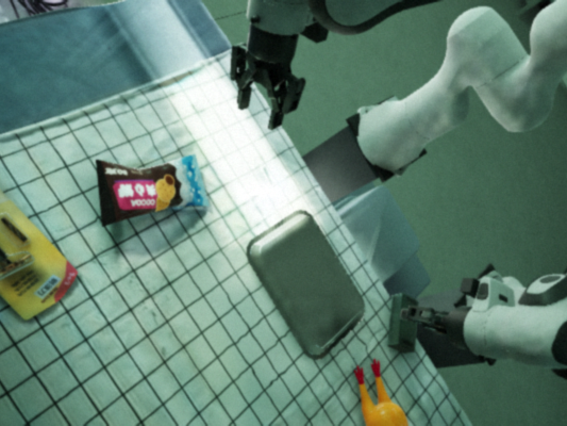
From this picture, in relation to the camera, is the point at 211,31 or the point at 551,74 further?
the point at 211,31

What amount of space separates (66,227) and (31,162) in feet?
0.359

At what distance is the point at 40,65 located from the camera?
2.774 ft

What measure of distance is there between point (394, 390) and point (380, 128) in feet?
1.828

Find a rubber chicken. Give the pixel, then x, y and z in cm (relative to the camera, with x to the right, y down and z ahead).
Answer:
(379, 411), at (17.4, 36.0, 95.0)

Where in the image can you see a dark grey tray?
(310, 259)

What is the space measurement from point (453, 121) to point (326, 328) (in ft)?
1.615

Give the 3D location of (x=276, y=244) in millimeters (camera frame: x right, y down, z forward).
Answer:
(-14, 58, 966)

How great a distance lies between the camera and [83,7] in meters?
0.923

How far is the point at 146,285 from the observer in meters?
0.824

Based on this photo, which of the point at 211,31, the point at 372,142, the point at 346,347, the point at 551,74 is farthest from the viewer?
the point at 372,142

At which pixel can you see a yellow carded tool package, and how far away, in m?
(9, 266), 0.704 m

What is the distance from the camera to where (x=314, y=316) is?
96.2 cm

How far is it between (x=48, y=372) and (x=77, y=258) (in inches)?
6.39

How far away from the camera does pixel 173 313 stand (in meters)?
0.836

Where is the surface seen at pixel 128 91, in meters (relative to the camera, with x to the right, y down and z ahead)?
(-0.270, -0.212, 0.920)

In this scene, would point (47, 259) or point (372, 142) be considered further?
point (372, 142)

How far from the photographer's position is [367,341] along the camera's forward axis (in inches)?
40.98

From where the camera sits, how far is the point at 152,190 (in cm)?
84.0

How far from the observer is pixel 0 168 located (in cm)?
75.7
